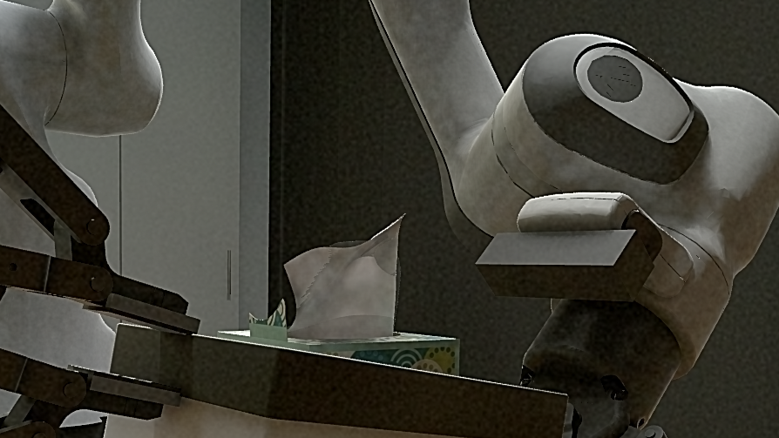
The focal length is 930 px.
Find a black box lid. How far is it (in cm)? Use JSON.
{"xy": [335, 385], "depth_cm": 31.4}
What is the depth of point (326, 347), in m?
0.52
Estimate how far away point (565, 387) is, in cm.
50.1
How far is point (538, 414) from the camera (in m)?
0.39
